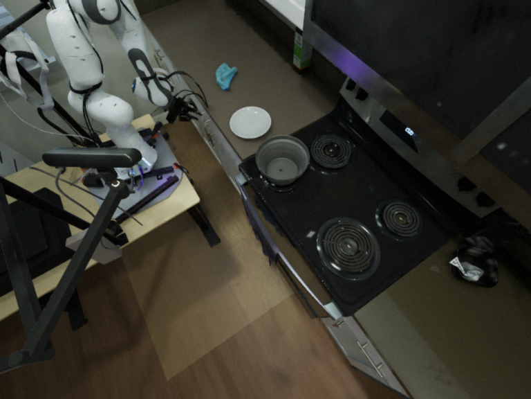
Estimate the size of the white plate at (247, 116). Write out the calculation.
Actual span ≈ 20.3 cm
Opposite edges: (229, 122), (270, 122)
Apparent span = 270 − 229 = 41 px
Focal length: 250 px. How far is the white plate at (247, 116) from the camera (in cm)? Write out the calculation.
Distance from the camera = focal length × actual span / apparent span = 250 × 20.3 / 41 = 123.8 cm
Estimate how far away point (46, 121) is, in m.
1.125
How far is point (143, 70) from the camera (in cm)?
97.8
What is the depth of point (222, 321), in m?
1.688
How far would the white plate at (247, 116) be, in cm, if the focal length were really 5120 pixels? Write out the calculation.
Distance from the camera = focal length × actual span / apparent span = 5120 × 20.3 / 41 = 2535.0 cm
